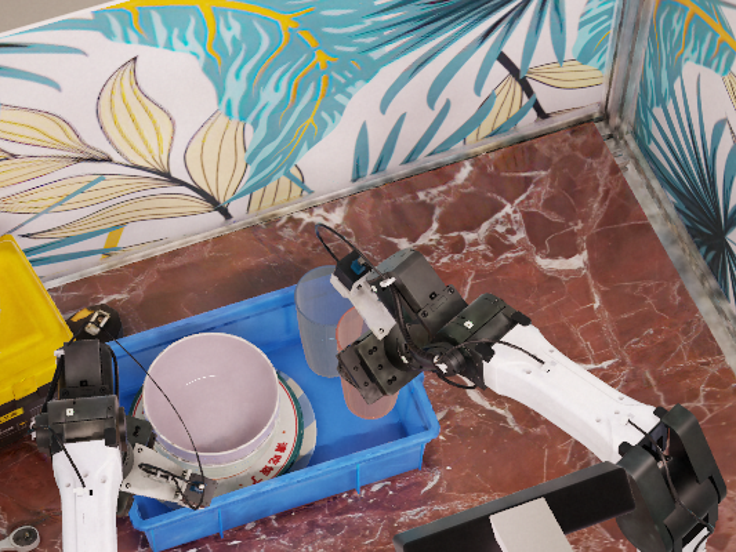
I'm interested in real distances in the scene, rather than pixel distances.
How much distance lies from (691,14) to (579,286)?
362mm

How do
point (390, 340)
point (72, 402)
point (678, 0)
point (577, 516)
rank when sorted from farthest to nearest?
point (678, 0), point (390, 340), point (72, 402), point (577, 516)

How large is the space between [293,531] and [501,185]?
0.551 meters

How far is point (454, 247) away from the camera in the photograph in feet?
8.715

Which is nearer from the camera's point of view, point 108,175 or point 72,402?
point 72,402

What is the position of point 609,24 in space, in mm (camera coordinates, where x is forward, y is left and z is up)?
(2677, -303, 316)

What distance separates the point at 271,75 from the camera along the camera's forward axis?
2.505 meters

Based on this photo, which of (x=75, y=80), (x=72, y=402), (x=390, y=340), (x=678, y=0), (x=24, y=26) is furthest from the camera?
(x=678, y=0)

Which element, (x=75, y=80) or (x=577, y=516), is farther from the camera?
(x=75, y=80)

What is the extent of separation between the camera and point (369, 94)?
2.607m

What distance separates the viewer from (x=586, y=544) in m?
2.439

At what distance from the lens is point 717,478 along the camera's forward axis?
6.647ft

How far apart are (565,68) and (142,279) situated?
60.1cm

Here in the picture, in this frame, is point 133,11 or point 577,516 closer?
point 577,516

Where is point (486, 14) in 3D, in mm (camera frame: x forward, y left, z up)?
(2569, -143, 315)

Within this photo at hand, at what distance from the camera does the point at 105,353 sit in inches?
83.80

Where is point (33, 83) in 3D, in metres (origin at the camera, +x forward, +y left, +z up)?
(2.355, 0.370, 0.213)

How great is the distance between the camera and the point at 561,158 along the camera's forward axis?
2733 mm

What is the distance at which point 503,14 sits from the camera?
2.581 m

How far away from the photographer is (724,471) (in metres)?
2.492

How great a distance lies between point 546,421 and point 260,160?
477 mm

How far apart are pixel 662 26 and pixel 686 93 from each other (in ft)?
0.294

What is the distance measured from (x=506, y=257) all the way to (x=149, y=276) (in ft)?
1.450
